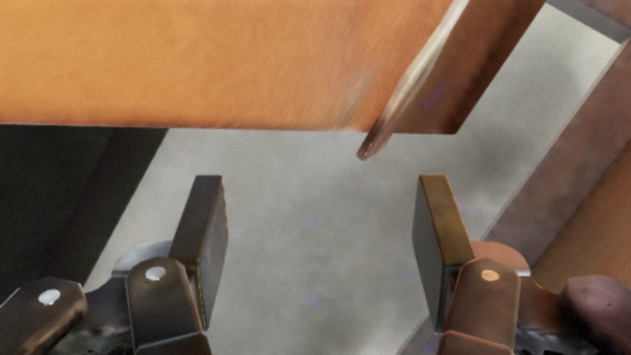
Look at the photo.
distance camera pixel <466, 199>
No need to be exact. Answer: 0.90 metres
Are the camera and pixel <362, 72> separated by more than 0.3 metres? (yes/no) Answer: no
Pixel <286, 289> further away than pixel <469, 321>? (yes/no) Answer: yes
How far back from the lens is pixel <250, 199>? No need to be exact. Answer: 1.01 metres
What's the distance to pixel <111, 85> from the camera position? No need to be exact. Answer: 0.05 metres
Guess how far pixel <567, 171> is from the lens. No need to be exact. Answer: 0.52 metres
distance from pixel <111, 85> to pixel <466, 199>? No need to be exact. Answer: 0.89 metres
